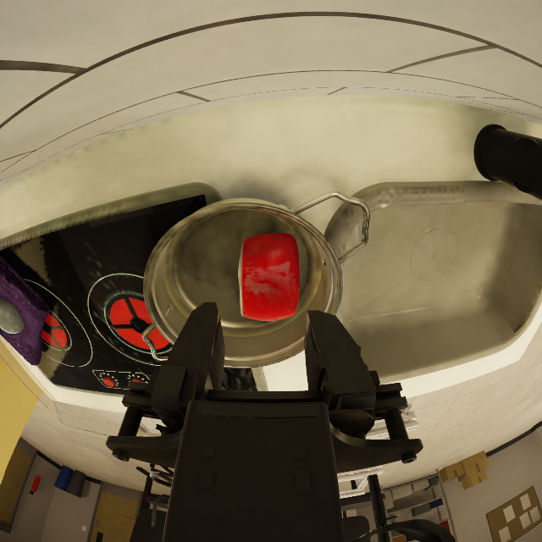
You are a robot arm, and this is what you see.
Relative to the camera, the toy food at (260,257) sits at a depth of 11.9 centimeters.
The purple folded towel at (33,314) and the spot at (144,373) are 11.2 centimeters apart.
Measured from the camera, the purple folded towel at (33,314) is 15.9 centimeters away.
